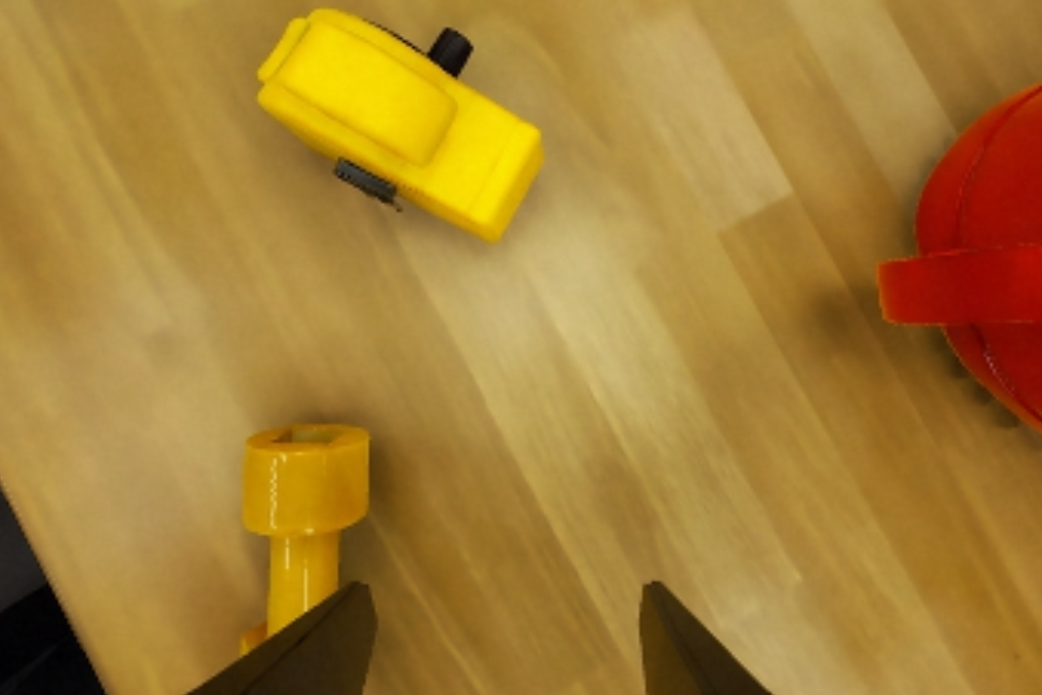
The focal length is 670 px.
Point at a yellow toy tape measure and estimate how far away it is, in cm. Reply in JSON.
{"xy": [370, 136], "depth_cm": 13.8}
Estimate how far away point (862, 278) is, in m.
0.195
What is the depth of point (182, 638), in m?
0.175
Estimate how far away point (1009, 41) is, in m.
0.204
